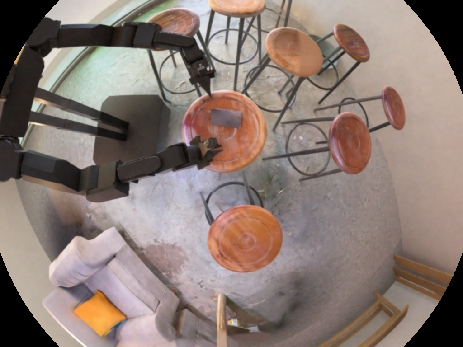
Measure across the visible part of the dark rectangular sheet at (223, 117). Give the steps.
Real size ~ 11.6 cm
Edge pixels: (210, 116), (240, 119)
Size in the image = sqrt((240 - 210)**2 + (119 - 116)**2) = 30 px
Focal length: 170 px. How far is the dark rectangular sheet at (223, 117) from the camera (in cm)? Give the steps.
Depth = focal length * real size / size in the image = 170 * 11.6 / 30 = 65.7 cm
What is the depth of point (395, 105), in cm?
67.4
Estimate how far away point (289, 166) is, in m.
1.438
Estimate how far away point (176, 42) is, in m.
0.450
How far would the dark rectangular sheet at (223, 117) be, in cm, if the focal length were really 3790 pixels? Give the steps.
Depth = focal length * real size / size in the image = 3790 * 11.6 / 30 = 1465.5 cm
